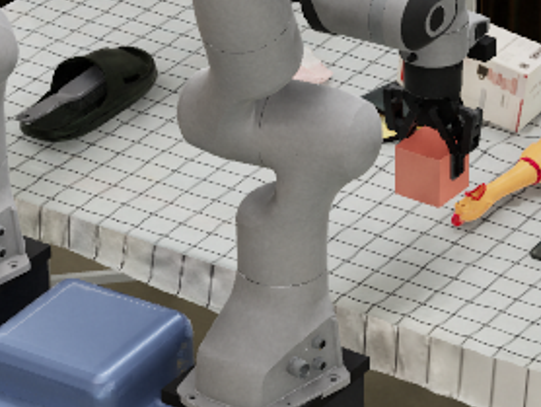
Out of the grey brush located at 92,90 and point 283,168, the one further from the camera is the grey brush located at 92,90.
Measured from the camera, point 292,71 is 4.04 m away.
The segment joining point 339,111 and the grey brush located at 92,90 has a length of 0.88 m.
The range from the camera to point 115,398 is 4.29 m.
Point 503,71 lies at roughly 4.82 m from the camera.
